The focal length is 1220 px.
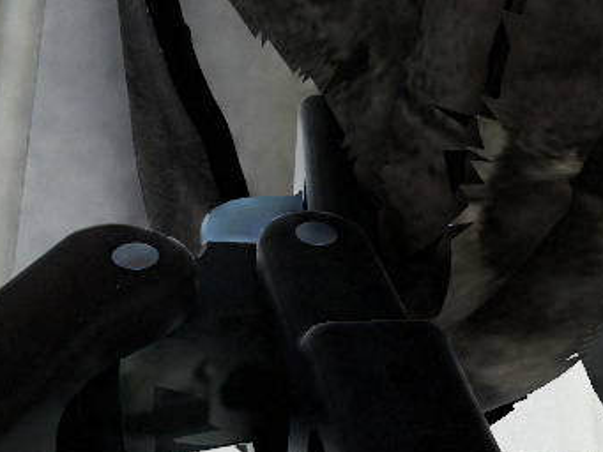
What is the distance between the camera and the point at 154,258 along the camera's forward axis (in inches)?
4.62

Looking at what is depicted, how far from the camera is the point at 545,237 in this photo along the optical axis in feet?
0.426

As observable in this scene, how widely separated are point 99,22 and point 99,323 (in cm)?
12.8

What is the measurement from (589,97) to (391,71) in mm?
22

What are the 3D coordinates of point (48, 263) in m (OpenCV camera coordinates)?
(-0.024, 0.004, 0.115)

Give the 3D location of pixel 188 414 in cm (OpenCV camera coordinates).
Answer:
(-1.1, 1.9, 12.2)

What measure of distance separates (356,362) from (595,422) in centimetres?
13.5

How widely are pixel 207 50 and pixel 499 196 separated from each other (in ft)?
0.376

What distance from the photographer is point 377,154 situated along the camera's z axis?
13.5 cm

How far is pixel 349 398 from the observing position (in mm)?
94

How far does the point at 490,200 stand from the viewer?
0.405 ft

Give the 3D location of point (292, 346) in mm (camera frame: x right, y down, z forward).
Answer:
(-1, 11, 108)

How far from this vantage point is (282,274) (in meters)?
0.117

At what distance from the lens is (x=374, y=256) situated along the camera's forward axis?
0.397 ft

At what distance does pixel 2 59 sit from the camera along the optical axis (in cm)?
22.5

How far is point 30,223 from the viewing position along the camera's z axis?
0.688ft
